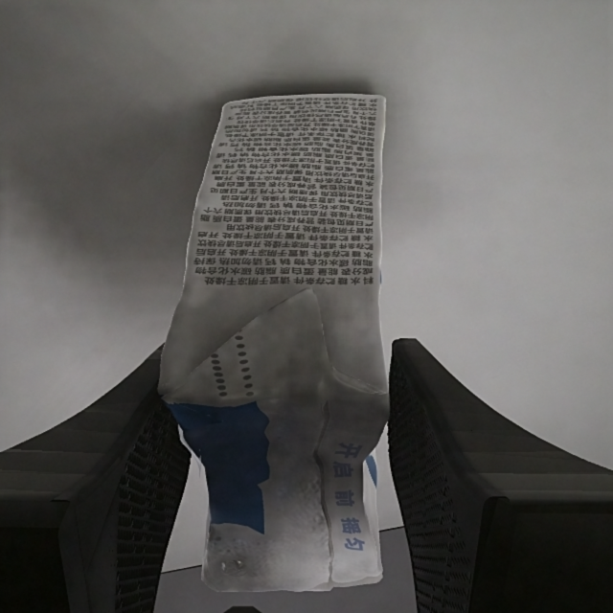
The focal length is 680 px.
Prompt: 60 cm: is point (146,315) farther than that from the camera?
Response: No

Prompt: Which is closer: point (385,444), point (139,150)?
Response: point (139,150)

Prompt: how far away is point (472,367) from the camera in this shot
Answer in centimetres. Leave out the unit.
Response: 26.1

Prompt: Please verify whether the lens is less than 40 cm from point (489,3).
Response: Yes

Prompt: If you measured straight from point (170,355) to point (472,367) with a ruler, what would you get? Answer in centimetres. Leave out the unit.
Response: 18.2

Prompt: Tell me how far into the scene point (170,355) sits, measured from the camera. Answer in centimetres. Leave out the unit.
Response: 10.1

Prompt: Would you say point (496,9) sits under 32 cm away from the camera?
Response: Yes

